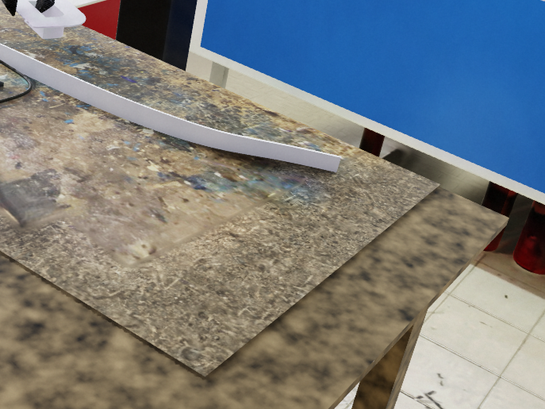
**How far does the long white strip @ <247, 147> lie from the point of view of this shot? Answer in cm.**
164

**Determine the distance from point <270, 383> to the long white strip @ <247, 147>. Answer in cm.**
61

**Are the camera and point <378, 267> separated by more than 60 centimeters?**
yes

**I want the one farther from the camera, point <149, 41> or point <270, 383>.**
point <149, 41>

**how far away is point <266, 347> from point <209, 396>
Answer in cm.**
13

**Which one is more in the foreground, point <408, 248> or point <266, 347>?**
point <266, 347>

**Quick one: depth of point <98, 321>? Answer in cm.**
117

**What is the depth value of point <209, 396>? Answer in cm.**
109

